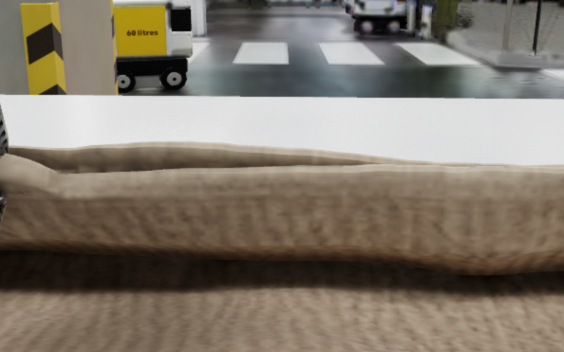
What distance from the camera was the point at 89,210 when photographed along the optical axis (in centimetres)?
20.4

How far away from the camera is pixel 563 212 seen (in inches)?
7.85

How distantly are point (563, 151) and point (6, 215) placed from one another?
357 mm

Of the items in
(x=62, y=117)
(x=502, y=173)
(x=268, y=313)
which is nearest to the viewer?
(x=502, y=173)

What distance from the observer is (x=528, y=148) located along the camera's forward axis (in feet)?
1.481

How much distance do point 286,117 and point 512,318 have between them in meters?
0.335

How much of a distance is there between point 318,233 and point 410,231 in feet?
0.091

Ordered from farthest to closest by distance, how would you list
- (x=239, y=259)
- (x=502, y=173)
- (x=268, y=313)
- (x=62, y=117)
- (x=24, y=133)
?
(x=62, y=117), (x=24, y=133), (x=239, y=259), (x=268, y=313), (x=502, y=173)

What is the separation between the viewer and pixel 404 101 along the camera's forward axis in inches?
23.47

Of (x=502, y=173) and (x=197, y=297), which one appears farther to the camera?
(x=197, y=297)

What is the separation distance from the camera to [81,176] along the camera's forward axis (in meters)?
0.200

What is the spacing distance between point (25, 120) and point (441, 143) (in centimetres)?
30.5

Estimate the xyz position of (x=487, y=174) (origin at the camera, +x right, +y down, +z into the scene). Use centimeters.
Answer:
(5.7, -0.1, 19.2)

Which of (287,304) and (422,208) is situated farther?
(287,304)

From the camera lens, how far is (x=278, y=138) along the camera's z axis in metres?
0.471

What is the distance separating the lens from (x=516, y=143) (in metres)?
0.463

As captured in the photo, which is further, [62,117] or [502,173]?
[62,117]

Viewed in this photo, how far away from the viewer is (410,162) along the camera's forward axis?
0.200 m

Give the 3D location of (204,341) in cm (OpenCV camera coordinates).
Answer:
(-2.2, 4.6, 19.3)

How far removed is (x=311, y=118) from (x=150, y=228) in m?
0.330

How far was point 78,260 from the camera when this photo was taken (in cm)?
25.4

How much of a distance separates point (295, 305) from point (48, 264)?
9.5 centimetres

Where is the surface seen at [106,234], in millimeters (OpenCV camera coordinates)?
(-54, 18, 214)
